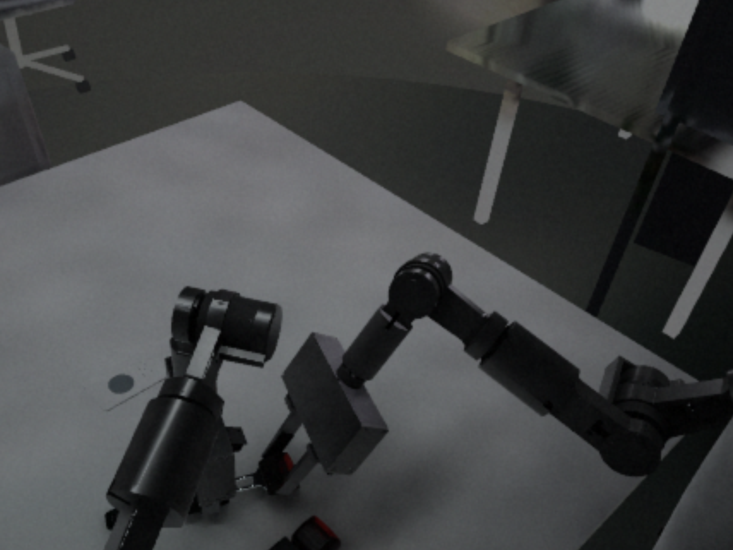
In this image, the depth of the surface at (71, 424) is roughly 104 cm.
The estimated depth of the surface at (298, 278) from the camera is 134 cm.
By my estimate, the surface at (386, 338) is 87 cm from the camera.
Comparing how far the surface at (444, 538) and the surface at (249, 329) are from the camera, the farther is the surface at (444, 538).
Looking through the camera, the surface at (211, 244) is about 139 cm away.
